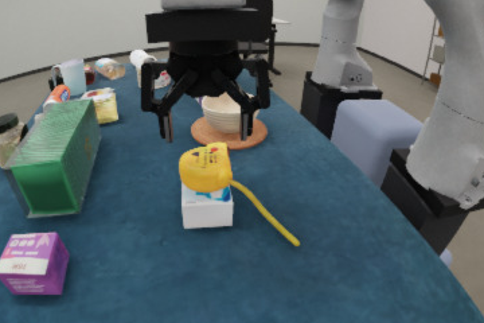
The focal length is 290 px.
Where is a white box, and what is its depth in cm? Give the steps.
Location: (202, 213)
Opposite edges: (181, 205), (232, 205)
Size in the image = 232 − 181 = 51 px
Actual size ≈ 6.2 cm
Depth = focal length × actual size ÷ size in the image = 290 × 6.2 ÷ 51 = 35.3 cm
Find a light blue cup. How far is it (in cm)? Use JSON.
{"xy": [69, 73], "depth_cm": 75.9}
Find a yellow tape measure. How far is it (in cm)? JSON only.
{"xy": [196, 166], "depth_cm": 35.1}
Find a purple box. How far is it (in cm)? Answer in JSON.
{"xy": [24, 265], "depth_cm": 26.3}
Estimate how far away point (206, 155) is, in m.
0.369
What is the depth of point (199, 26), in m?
0.205
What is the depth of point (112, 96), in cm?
60.8
